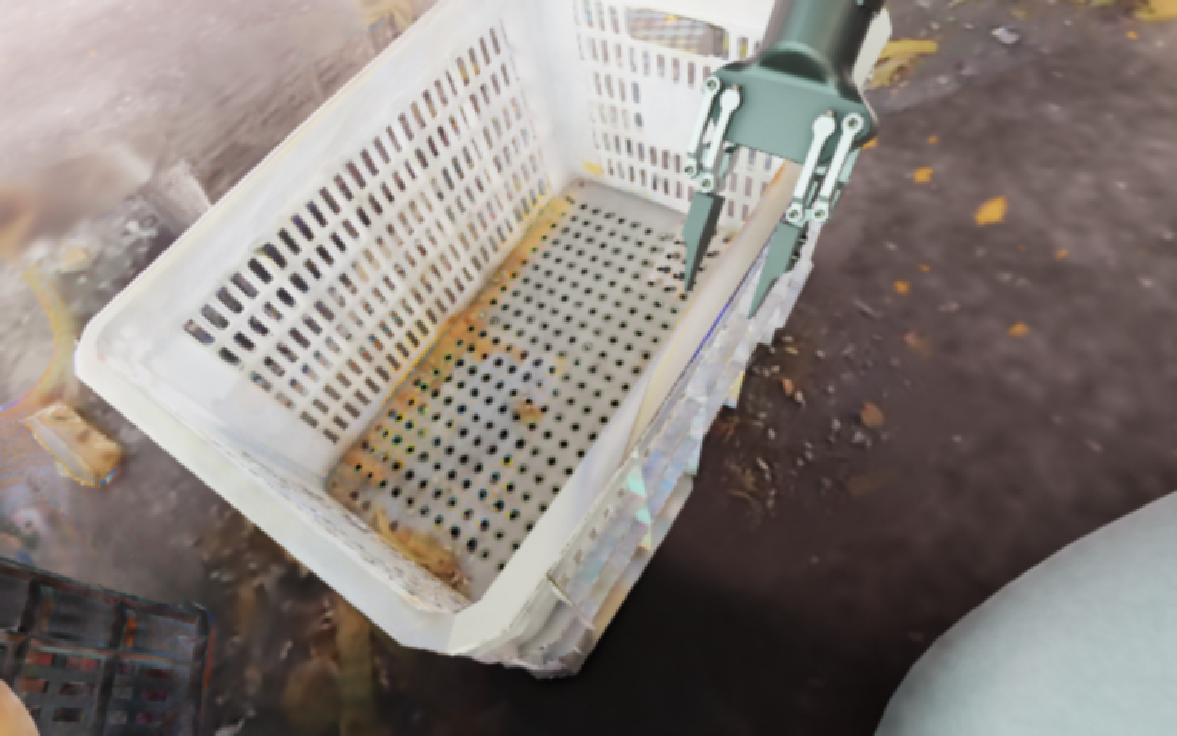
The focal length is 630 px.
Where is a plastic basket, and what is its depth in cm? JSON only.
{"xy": [129, 341], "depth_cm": 43.3}
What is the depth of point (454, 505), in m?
0.613
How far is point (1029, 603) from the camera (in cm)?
31.6
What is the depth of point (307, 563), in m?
0.313
